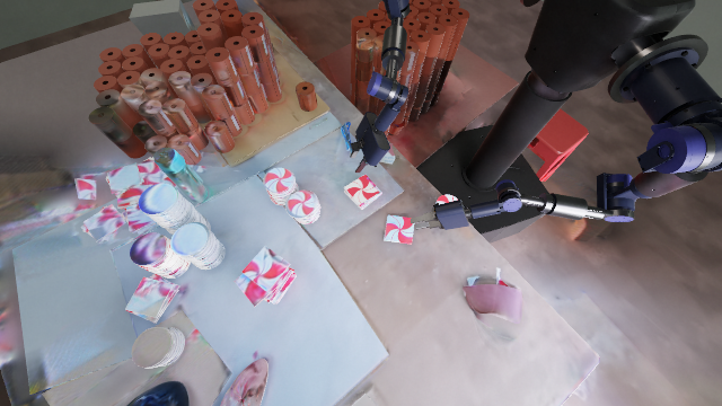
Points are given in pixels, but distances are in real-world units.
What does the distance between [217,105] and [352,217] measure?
63.2cm

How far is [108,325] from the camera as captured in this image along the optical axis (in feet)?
2.90

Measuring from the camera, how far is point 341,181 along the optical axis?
1.15 meters

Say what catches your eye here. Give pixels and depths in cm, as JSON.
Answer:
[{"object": "brown cardboard sheet", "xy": [290, 120], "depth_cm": 127.1}, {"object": "swirl square", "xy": [405, 229], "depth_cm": 106.4}, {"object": "pink curved band", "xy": [481, 301], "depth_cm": 95.0}, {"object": "brown cylinder", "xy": [123, 80], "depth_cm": 108.8}]

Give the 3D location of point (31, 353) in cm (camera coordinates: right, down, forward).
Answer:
(-94.3, 43.0, 84.3)

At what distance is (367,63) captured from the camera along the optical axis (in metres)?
1.25

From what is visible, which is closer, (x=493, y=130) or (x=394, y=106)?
(x=394, y=106)

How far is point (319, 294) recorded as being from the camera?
95.4 centimetres

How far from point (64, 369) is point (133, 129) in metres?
0.80

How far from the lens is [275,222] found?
41.80 inches

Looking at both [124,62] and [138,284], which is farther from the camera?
[124,62]

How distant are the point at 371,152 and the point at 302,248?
1.328ft

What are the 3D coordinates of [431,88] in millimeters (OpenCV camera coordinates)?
(358, -581, 1497)

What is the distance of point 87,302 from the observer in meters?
0.91

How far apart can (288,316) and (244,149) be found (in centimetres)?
67.7

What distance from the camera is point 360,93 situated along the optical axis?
4.549ft

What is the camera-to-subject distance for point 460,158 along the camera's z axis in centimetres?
155.7

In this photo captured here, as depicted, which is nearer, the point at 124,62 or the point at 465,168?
the point at 124,62
